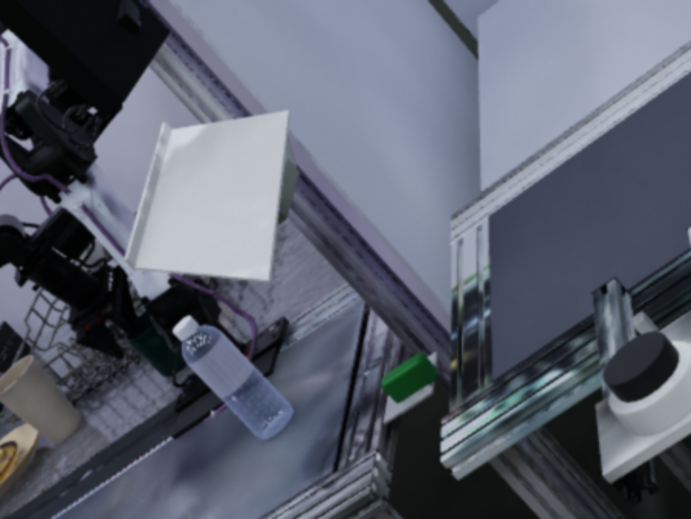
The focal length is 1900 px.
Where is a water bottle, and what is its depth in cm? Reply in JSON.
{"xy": [202, 349], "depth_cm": 231.3}
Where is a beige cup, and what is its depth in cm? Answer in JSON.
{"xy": [28, 388], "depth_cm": 293.9}
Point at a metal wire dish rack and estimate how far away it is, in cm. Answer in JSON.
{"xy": [110, 325], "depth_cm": 294.8}
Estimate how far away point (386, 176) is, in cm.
236.6
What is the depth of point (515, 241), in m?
2.27
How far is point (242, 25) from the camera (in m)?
2.25
